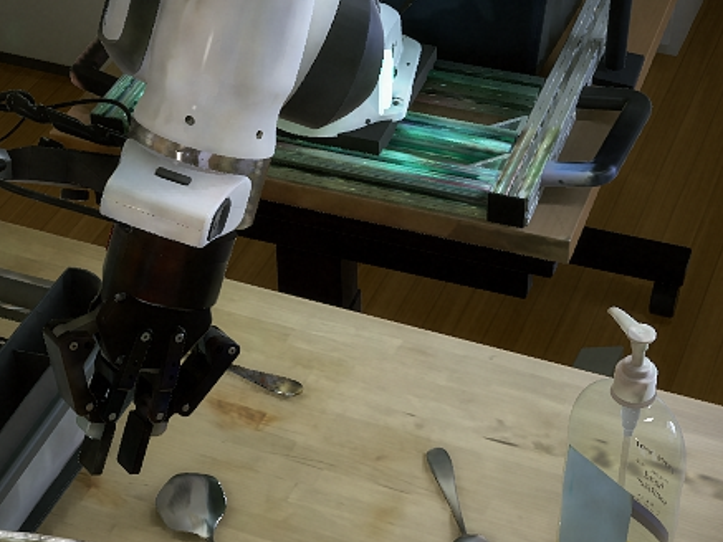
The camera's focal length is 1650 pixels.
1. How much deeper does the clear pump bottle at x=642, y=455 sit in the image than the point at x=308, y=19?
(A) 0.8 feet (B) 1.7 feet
A
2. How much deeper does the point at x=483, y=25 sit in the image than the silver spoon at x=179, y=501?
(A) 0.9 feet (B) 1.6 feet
B
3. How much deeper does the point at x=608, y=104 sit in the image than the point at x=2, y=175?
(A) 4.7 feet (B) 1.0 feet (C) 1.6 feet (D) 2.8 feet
D
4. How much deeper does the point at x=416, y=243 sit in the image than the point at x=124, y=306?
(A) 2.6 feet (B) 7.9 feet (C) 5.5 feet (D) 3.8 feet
A
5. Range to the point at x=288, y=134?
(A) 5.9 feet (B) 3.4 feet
A
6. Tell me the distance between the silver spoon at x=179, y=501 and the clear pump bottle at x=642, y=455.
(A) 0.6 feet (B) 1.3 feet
B
